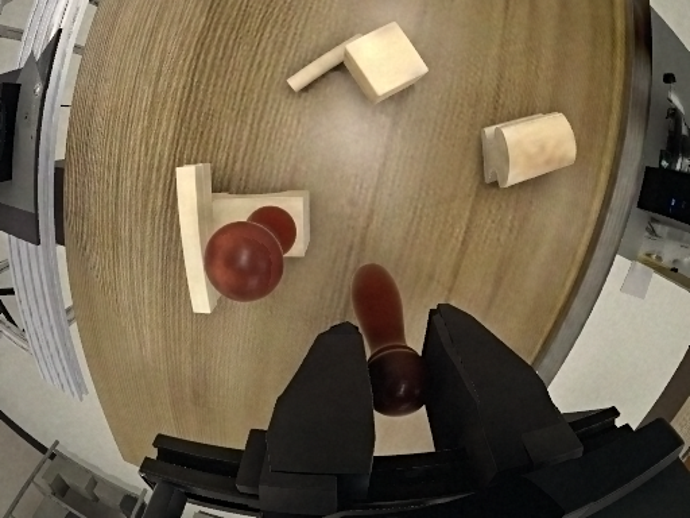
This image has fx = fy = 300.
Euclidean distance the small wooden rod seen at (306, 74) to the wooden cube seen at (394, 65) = 4.7cm.
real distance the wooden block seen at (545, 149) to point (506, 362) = 13.1cm.
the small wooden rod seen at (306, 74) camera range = 13.7cm.
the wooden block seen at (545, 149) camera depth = 12.8cm.
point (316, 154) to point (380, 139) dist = 3.7cm.
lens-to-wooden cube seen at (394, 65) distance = 11.9cm.
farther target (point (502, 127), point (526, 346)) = Point (526, 346).
